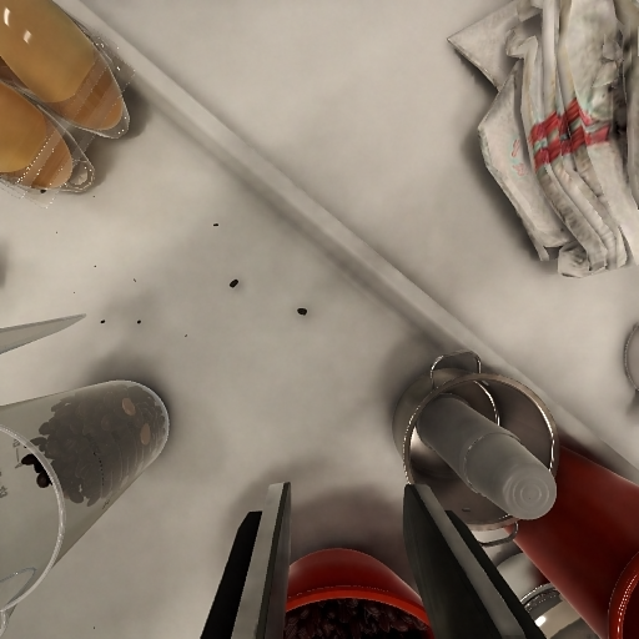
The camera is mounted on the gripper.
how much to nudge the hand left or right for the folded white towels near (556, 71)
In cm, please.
right 12.5
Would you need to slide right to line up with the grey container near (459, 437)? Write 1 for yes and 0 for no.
1
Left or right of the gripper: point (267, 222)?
left
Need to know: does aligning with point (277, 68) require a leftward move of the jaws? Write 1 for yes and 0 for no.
1
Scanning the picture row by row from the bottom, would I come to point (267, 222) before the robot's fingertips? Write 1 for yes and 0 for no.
0
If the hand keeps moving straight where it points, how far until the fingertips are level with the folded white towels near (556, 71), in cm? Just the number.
6.1
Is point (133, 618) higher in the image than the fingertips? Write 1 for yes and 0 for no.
0
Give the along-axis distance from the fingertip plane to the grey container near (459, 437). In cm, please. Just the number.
5.9
